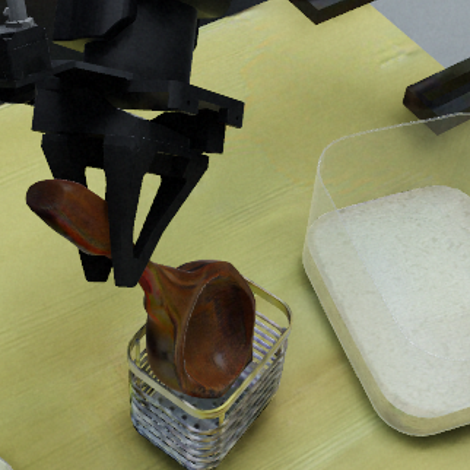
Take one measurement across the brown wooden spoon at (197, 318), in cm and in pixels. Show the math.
True size: about 8.2 cm
Endpoints: (197, 260), (197, 397)
Apparent size = 397 - 260 = 137 px
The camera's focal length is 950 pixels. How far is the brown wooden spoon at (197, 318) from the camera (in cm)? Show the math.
Depth = focal length * true size / apparent size = 950 * 8.2 / 137 = 56.9 cm
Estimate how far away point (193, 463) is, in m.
0.637
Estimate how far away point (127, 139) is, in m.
0.453
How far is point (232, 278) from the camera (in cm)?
59.2
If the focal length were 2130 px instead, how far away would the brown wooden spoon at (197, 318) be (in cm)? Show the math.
Depth = focal length * true size / apparent size = 2130 * 8.2 / 137 = 127.5 cm
